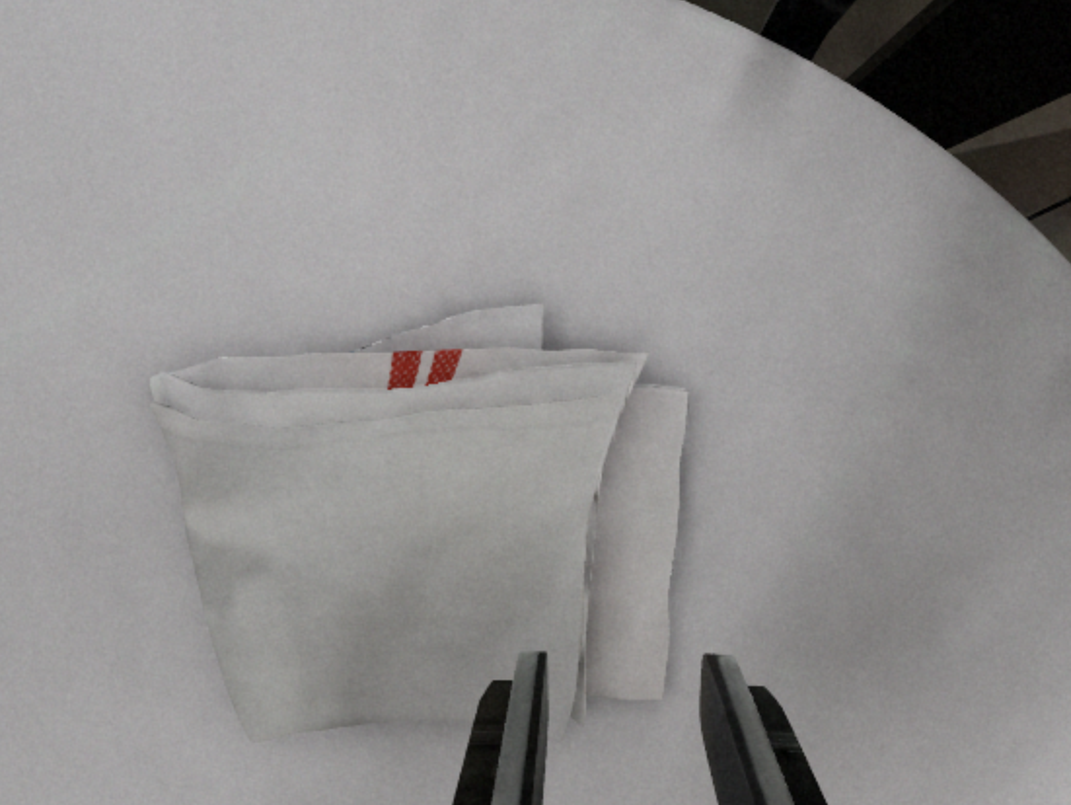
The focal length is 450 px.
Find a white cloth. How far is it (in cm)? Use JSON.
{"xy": [474, 499], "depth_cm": 15.8}
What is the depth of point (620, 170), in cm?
15.3
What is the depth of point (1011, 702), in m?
0.20
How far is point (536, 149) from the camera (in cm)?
15.2
